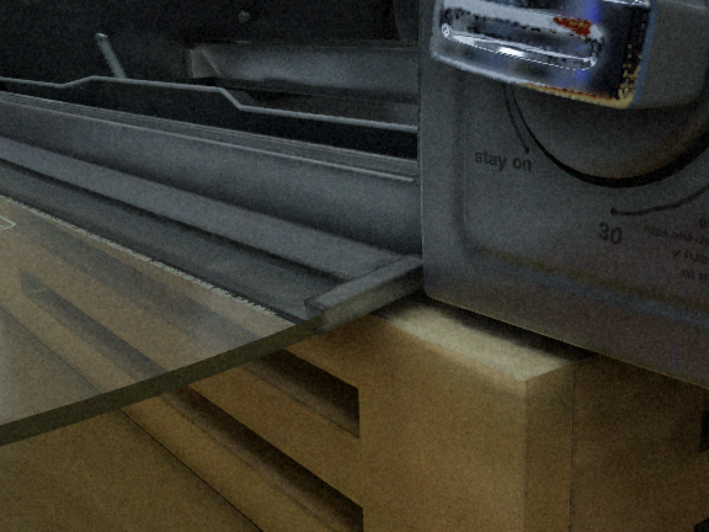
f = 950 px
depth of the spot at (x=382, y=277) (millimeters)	160
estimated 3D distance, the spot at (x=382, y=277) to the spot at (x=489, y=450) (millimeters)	34
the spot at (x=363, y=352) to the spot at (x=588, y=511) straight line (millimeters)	47
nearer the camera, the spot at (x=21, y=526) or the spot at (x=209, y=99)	spot at (x=21, y=526)
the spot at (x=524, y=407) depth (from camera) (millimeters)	136
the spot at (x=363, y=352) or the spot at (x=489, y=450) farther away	spot at (x=363, y=352)
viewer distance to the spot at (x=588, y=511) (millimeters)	150
